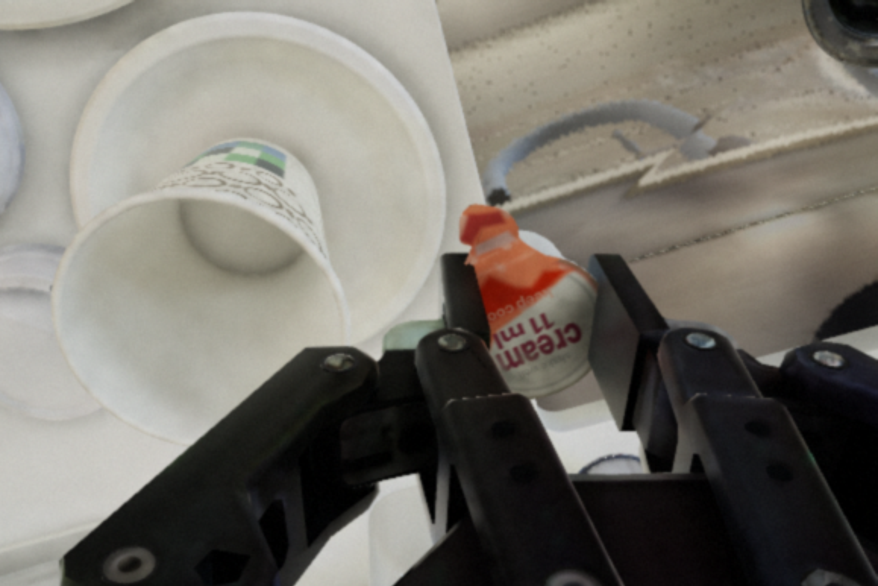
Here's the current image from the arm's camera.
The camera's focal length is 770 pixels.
Prompt: At what distance from the camera does the paper cup at 220,298 appear? Use a full sentence.
Response: In this image, the depth of the paper cup at 220,298 is roughly 32 cm.

Prompt: The paper cup at 220,298, left or right of the fingertips, and how much? Use a full sentence.
Response: I need to move sideways to line up with the paper cup at 220,298, and the move is 10 cm left.

Prompt: For the gripper to line up with the paper cup at 220,298, what vertical move in the tool frame is needed? Use a full sentence.
Response: The TCP, moving up or down in the tool frame to center on the paper cup at 220,298, needs to go 7 cm down.

